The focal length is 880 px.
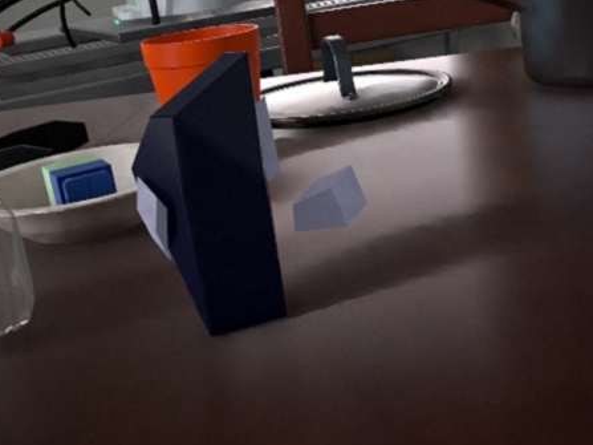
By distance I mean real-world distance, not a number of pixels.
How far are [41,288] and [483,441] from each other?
256 millimetres

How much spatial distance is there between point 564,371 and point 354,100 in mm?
451

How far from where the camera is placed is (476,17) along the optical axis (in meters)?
1.007

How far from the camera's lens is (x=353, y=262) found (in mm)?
408

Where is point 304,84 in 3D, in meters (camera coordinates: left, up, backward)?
(-0.008, 0.128, -0.827)

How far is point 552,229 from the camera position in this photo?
16.12 inches

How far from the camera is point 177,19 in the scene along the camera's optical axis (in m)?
1.185

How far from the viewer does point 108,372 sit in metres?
0.338

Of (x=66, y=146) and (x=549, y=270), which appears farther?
(x=66, y=146)

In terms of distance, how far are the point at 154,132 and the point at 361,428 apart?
135 mm

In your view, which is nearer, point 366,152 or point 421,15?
point 366,152

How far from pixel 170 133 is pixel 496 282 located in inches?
5.72

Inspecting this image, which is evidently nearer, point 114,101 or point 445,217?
point 445,217

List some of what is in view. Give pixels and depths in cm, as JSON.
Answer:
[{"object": "silver pot lid", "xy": [340, 101], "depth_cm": 71.2}]

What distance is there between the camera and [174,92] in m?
0.580

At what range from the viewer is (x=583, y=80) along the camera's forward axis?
67.4 centimetres

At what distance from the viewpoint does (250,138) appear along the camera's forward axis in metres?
0.344

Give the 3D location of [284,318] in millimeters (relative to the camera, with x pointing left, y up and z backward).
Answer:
(5, -39, -360)
